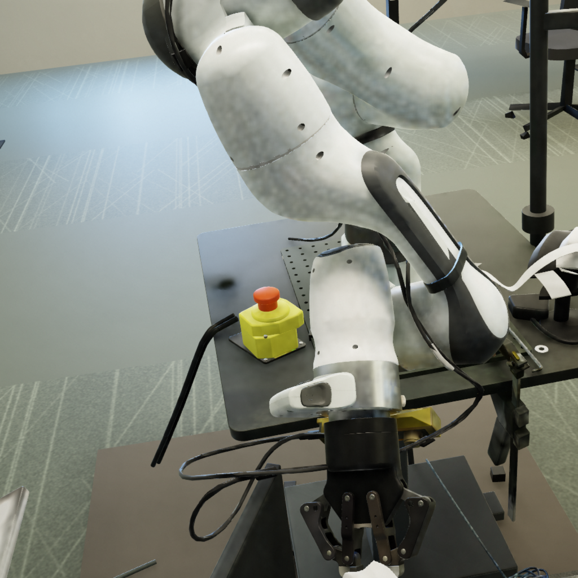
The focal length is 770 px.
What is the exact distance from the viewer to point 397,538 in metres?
1.581

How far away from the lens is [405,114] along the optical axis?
0.980 metres

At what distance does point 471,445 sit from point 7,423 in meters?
1.365

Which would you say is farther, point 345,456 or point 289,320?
point 289,320

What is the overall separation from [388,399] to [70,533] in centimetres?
141.3

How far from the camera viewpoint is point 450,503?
1718mm

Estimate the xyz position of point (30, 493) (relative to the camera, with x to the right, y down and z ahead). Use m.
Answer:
(-0.689, 0.543, 2.049)

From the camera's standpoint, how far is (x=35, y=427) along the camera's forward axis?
229.4cm

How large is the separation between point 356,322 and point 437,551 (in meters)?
1.019

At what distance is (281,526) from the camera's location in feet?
3.552

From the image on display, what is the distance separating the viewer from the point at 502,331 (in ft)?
2.621

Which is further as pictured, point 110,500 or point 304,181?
point 110,500

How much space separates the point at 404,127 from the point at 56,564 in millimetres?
1380

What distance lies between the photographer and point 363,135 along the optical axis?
3.509 ft

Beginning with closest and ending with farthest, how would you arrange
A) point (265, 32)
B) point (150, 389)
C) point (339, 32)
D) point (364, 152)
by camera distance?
point (265, 32)
point (364, 152)
point (339, 32)
point (150, 389)

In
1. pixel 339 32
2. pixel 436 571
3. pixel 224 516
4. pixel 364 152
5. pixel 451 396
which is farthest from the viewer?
pixel 224 516

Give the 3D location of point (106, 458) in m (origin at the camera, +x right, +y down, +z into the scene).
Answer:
(-0.503, 0.469, 2.129)

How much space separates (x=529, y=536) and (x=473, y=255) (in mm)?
756

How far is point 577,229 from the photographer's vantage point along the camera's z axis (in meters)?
1.114

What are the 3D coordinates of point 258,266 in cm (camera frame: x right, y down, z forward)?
(-5.7, -4.2, 143.9)

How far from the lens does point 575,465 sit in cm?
194.1

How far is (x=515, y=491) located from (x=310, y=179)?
67.5 centimetres
